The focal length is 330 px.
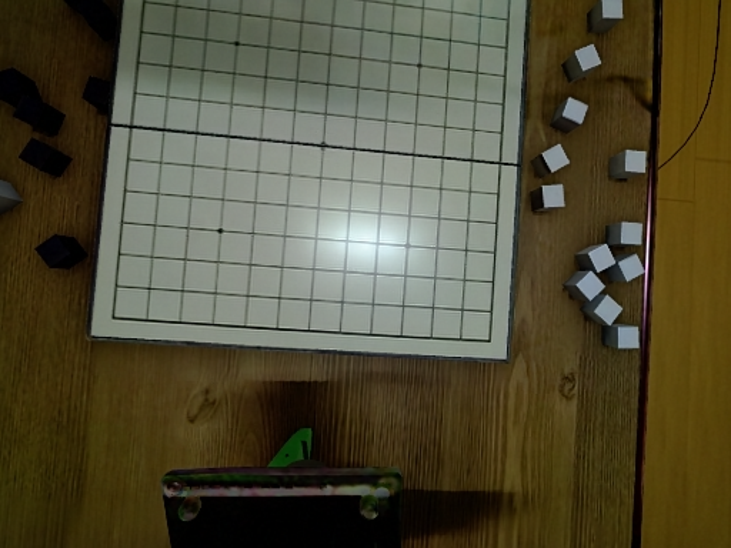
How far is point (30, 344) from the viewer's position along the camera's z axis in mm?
152

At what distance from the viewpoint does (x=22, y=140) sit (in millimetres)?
154

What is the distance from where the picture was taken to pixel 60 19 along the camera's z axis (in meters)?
0.157

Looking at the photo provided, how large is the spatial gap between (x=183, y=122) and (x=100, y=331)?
3.85 inches

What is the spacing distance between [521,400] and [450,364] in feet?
0.138

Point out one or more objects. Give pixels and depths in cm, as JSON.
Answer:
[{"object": "white cube", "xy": [568, 112], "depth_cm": 16.3}, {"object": "black cube", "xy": [60, 250], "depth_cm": 14.4}]

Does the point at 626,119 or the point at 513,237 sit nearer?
the point at 513,237

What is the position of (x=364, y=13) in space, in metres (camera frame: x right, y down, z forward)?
(0.000, -0.121, 0.152)

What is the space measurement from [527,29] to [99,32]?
7.99 inches

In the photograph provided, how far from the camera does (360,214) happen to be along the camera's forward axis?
14.9 cm

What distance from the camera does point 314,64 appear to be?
0.149 metres

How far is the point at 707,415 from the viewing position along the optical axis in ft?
3.218

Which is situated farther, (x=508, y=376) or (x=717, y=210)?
(x=717, y=210)

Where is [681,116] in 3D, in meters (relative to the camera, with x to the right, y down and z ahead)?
(0.971, -0.484, 1.002)

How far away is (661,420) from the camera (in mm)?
970

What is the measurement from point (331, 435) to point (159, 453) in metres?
0.082

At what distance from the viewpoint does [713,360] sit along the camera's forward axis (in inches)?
38.86
